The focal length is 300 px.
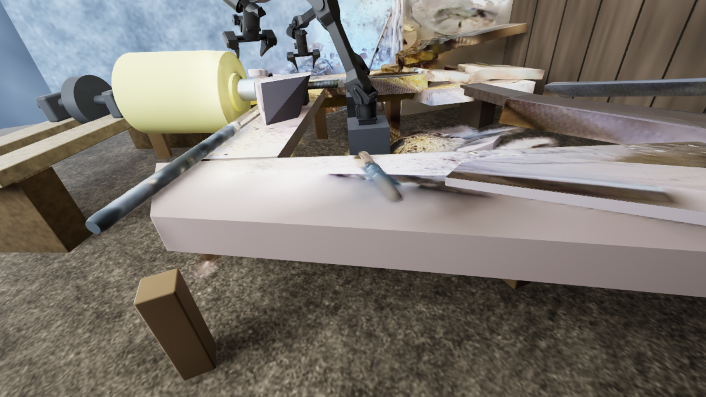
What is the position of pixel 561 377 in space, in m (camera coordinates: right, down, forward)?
(0.433, 0.371, 0.637)

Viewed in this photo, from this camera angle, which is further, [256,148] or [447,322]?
[256,148]

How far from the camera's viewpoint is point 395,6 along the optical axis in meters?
2.440

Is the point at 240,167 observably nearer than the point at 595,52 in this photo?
Yes

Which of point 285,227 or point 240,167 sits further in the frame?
point 240,167

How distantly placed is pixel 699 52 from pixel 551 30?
0.745 m

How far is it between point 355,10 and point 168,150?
1975 millimetres

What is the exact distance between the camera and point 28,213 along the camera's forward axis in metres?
1.021

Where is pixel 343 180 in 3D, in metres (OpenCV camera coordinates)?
(-0.020, -0.043, 0.709)

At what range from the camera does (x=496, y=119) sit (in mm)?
2039

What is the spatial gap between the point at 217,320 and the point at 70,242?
2.472 ft

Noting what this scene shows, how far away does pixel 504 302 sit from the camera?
0.812 meters

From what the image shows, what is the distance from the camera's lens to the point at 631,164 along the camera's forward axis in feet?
2.036

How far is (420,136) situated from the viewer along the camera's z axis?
191.5 centimetres

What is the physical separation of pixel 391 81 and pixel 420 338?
1.329 meters

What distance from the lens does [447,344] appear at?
71.7cm

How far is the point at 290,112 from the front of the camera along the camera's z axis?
3.693 ft

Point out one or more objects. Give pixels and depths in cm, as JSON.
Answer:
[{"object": "rough block", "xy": [288, 92], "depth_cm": 106.7}, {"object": "long dark tool handle", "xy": [191, 158], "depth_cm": 81.1}]
